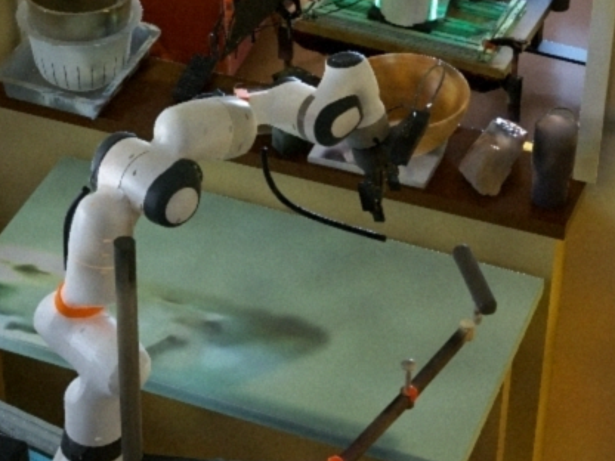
The distance from the camera to the metallic bowl near x=82, y=8 is 4.5 metres.
The direct distance between point x=6, y=378 and the metallic bowl near x=82, y=8 works out to 1.0 metres.
Between point x=386, y=50 and the white colander near x=79, y=59, the one that comes first in depth is the white colander near x=79, y=59.
